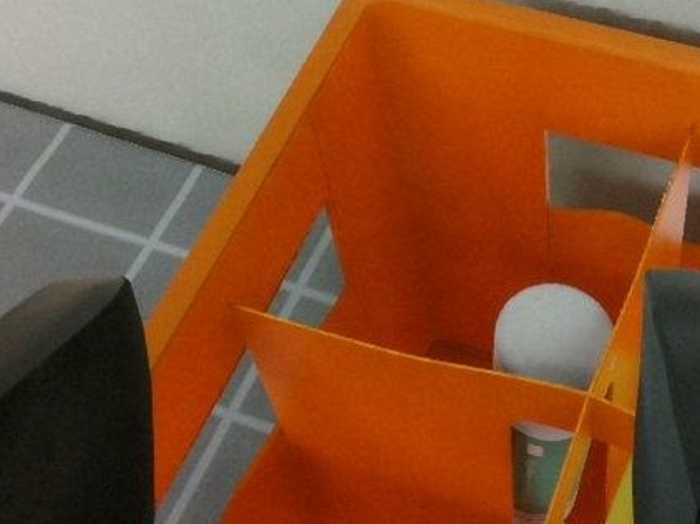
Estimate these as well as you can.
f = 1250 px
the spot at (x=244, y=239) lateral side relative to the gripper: Left.
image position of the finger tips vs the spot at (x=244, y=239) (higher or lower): Lower.
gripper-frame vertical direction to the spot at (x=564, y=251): Down.
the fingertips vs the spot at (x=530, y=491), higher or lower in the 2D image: Higher.
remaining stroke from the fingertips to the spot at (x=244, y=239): 3.8 in.
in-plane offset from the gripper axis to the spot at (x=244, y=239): 1.2 in to the left / 1.5 in down.
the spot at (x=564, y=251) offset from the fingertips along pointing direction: 6.2 in.
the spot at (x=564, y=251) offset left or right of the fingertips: 1.0 in to the right.
